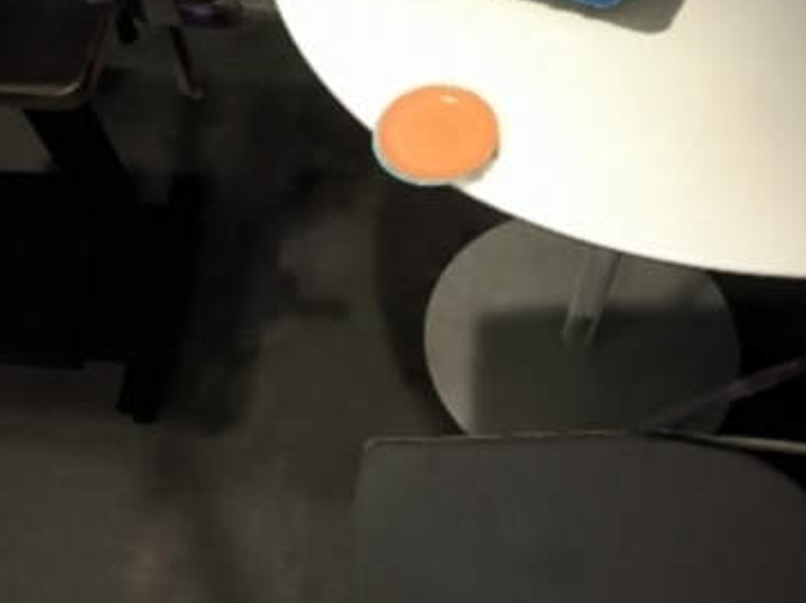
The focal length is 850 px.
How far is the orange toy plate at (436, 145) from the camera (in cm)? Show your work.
True size ≈ 9.7 cm
Opposite edges: (377, 132), (498, 132)
Size in the image = 498 - 377 = 121 px
Depth = focal length × true size / size in the image = 850 × 9.7 / 121 = 68.1 cm
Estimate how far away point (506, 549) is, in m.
0.809
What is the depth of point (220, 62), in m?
2.241
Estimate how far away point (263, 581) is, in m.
1.608
